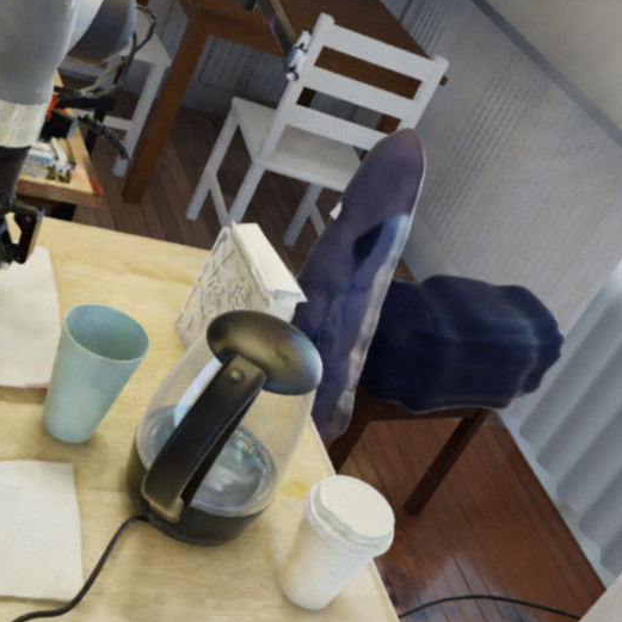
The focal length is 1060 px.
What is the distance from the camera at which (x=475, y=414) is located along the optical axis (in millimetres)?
2580

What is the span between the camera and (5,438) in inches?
40.86

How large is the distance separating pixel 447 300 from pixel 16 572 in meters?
1.48

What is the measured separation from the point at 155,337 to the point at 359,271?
2.094 ft

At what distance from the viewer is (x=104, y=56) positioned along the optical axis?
1053mm

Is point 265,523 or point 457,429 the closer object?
point 265,523

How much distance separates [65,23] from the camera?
936mm

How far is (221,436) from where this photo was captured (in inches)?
37.37

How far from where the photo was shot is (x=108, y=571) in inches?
37.79

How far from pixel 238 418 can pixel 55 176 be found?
2.573 ft

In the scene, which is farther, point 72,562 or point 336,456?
point 336,456

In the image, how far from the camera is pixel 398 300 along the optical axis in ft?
7.32

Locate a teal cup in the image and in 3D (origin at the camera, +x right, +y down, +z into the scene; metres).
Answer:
(102, 342), at (-0.216, 0.032, 1.083)

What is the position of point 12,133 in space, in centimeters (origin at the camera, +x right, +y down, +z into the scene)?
(-27.8, -16.6, 97.6)

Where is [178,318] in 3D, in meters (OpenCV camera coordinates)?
(-0.166, 0.009, 1.317)

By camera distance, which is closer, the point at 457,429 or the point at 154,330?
the point at 154,330

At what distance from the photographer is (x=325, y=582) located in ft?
3.29

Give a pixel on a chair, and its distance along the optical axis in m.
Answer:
[460, 334], 2.219 m

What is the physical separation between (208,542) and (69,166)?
0.75 meters

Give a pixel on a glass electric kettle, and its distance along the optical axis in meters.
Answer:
(186, 462), 0.900 meters

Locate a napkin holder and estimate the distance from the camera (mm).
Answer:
[232, 271], 1221 mm
